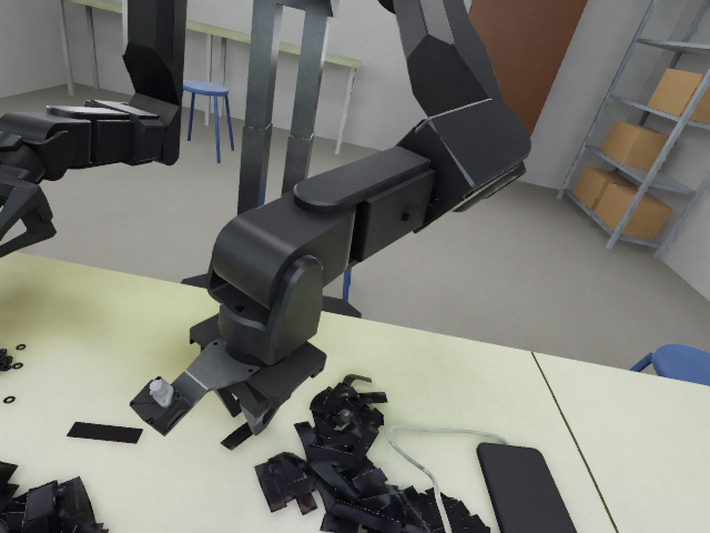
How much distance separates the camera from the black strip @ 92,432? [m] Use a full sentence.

From the lens, the black strip @ 92,432 is about 0.369 metres away.

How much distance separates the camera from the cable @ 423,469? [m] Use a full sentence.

From the lens, the cable @ 423,469 is about 0.361 metres away.

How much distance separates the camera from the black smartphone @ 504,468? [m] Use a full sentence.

From the lens, the black smartphone @ 504,468 is about 0.418 metres away.

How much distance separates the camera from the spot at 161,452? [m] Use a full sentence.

From the lens, the spot at 161,452 is about 0.369 metres away.

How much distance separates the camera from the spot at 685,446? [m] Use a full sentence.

From the lens, the spot at 685,446 is about 0.506 metres away.

